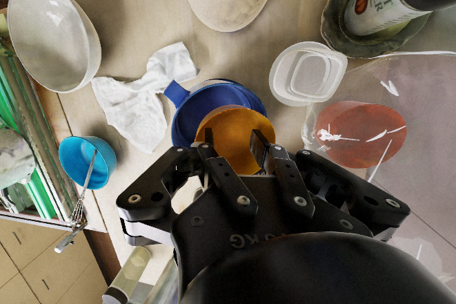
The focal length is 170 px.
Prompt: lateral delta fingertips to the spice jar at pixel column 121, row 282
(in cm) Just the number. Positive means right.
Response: -20

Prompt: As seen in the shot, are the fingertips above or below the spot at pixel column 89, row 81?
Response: below

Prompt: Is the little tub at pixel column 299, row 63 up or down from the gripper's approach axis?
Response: up

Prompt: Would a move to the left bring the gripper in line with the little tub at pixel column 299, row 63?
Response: no

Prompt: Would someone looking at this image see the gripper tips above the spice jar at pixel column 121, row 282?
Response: yes

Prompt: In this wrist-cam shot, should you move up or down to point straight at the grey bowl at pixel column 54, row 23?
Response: up

